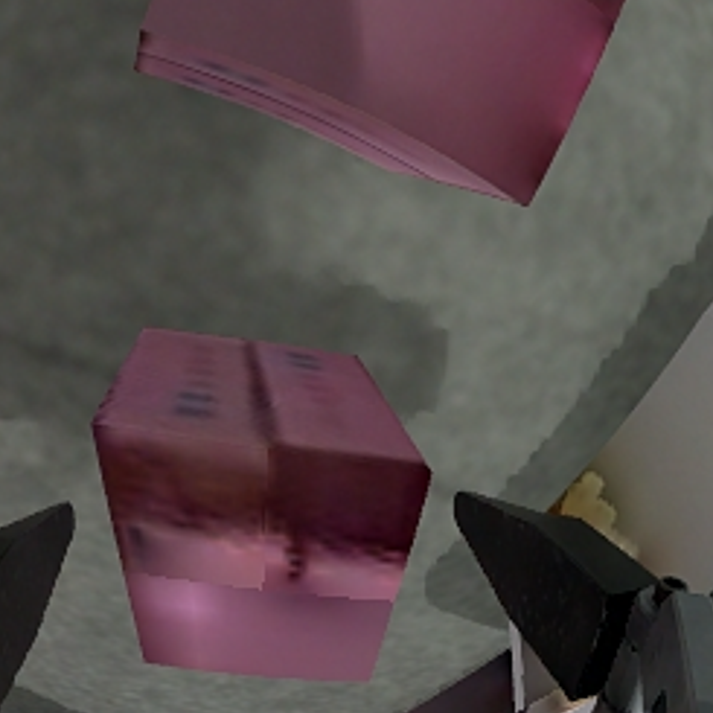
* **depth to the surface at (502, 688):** 23.0 centimetres
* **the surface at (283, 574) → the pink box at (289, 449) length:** 3.2 centimetres
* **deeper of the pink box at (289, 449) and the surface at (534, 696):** the surface at (534, 696)
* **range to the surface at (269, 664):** 12.2 centimetres
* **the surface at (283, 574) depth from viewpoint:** 10.6 centimetres
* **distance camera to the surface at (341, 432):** 10.6 centimetres
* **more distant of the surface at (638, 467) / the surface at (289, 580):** the surface at (638, 467)
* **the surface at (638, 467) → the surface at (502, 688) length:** 14.2 centimetres
